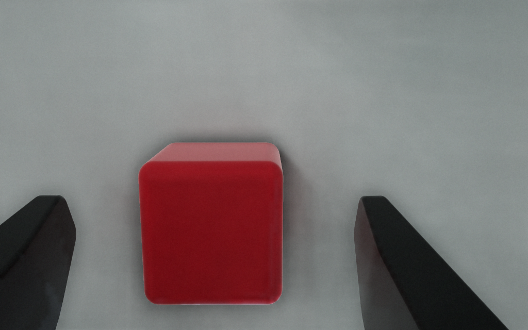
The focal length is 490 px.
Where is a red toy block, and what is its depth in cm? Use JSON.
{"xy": [196, 208], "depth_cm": 8.2}
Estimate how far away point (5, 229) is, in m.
0.073
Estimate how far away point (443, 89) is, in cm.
10.4
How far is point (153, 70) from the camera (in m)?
0.104
